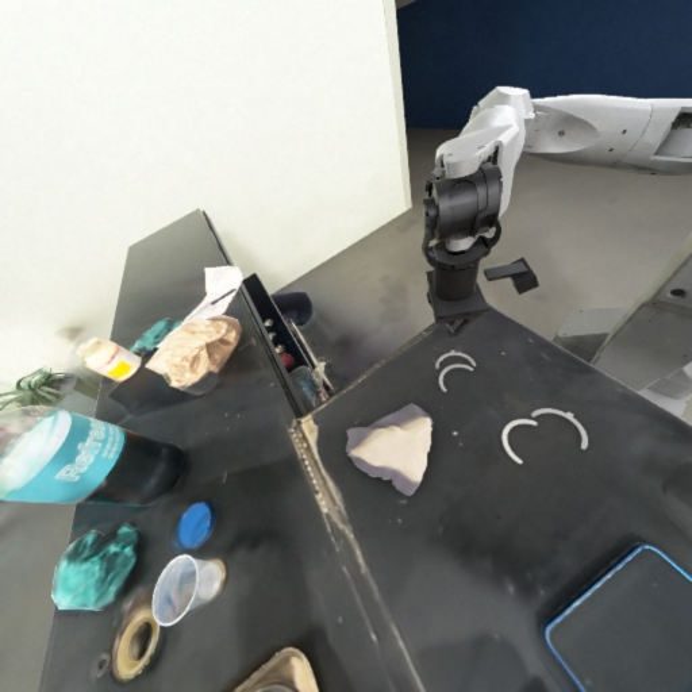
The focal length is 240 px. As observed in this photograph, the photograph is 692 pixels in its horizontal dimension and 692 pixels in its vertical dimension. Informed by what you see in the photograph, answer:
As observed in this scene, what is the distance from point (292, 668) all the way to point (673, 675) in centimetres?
37.9

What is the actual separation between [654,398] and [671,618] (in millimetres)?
1271

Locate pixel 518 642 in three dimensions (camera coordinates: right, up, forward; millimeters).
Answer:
(186, -320, 263)

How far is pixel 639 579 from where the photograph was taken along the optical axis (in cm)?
25.6

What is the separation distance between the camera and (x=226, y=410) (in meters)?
0.563

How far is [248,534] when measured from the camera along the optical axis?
398 millimetres

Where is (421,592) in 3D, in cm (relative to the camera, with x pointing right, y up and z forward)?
(9.4, -30.8, 30.4)

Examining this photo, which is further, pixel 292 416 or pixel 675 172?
pixel 675 172

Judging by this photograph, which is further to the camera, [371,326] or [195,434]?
[371,326]

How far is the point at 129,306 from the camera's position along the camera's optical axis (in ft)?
3.483

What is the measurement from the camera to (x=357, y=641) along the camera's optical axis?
295mm

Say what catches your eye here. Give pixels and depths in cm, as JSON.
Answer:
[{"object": "translucent plastic cup", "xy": [187, 585], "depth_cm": 36.3}, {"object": "tan ring", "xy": [129, 671], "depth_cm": 33.5}, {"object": "white cloth", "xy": [408, 437], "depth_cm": 38.2}, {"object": "blue round lid", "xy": [193, 518], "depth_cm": 42.3}, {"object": "white crumpled sheet", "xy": [215, 285], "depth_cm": 92.4}, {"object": "crumpled teal rag", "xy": [81, 585], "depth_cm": 39.3}]

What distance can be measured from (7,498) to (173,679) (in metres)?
0.319

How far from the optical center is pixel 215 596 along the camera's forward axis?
36.2 cm

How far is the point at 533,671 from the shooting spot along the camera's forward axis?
250mm

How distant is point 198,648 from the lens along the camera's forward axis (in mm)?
334

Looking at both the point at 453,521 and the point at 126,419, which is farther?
the point at 126,419

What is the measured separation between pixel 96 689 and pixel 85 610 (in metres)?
0.113
